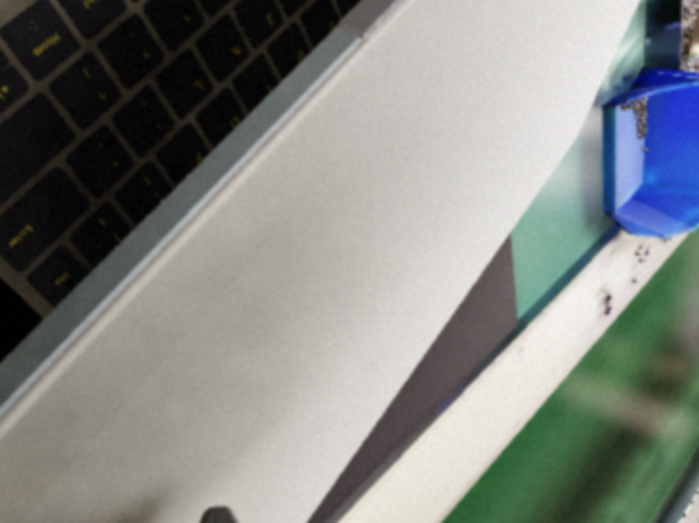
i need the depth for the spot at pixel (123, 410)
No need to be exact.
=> Approx. 8 centimetres.
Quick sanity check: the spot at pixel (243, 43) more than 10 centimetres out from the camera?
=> Yes.
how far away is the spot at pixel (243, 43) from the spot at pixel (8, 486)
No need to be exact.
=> Approx. 16 centimetres.
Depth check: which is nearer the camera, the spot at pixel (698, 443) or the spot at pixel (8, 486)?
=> The spot at pixel (8, 486).
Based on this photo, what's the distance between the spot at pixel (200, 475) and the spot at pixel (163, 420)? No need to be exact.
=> Approx. 3 centimetres.
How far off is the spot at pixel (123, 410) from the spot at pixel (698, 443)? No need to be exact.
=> Approx. 105 centimetres.
